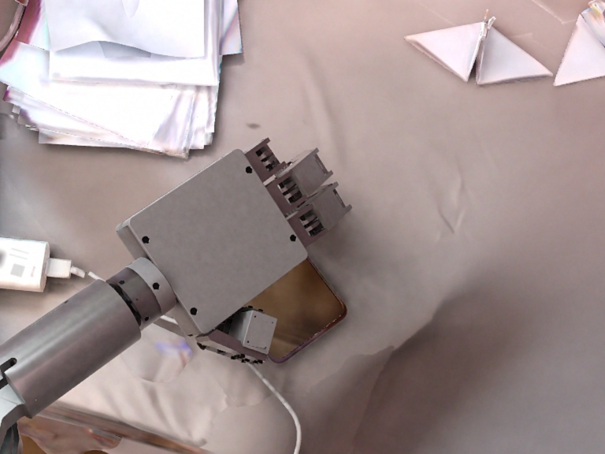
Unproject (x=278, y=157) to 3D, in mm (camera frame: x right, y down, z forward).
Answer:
(-21, -62, 932)

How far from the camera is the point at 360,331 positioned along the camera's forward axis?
89.1 centimetres

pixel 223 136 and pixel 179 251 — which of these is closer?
pixel 179 251

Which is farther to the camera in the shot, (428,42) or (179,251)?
(428,42)

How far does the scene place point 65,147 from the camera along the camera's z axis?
36.28 inches

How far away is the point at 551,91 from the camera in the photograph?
97.2 cm

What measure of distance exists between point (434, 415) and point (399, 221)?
0.568 feet

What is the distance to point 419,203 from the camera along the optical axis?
930 mm

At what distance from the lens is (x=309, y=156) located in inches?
31.84

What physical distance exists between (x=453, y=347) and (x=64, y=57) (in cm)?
42.0

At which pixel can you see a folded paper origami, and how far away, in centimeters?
[501,52], 97.6 centimeters

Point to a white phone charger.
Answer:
(16, 262)

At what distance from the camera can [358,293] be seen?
90.1 centimetres

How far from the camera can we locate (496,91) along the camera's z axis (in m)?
0.968

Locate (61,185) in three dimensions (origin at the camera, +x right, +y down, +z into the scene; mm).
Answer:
(-209, -36, 911)

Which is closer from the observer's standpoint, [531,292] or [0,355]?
[0,355]

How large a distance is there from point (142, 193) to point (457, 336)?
0.299 meters

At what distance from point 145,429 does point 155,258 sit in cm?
20.3

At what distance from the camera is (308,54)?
96.5 centimetres
